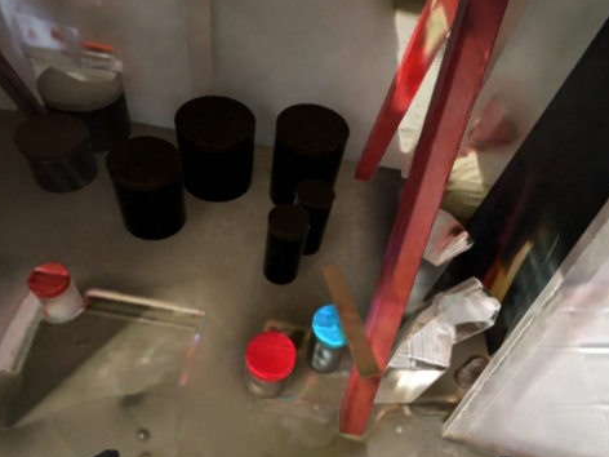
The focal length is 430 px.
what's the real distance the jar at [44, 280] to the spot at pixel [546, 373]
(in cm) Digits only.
92.9
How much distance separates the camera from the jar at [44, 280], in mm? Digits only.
835
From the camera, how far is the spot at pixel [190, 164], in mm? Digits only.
1090
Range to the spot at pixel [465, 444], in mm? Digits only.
843
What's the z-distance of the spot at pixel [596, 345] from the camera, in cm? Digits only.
66.2
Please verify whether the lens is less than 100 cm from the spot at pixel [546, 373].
Yep
